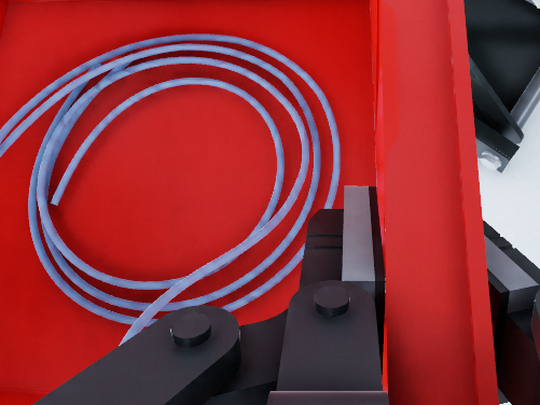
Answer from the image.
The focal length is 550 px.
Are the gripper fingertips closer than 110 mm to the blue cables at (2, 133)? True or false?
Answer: False.
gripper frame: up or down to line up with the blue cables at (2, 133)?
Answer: Down.
